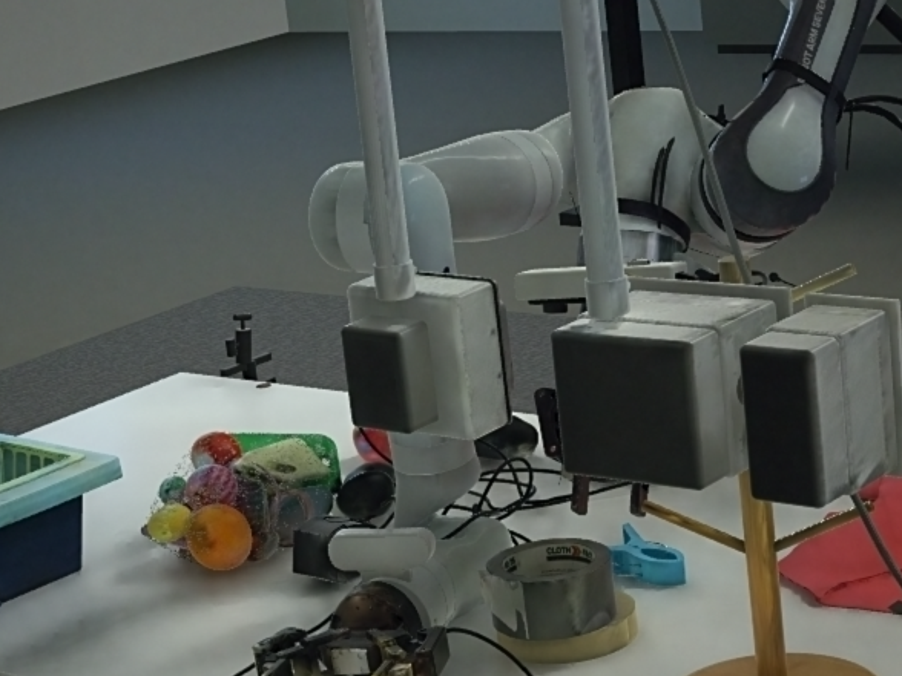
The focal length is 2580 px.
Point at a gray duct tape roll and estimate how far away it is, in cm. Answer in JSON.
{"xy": [536, 586], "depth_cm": 205.2}
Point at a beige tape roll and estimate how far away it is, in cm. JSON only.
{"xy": [623, 630], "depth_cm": 209.0}
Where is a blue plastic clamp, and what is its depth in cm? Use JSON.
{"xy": [666, 564], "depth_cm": 220.9}
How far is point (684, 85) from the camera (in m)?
1.801
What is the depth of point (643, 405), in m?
1.606
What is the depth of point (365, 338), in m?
1.741
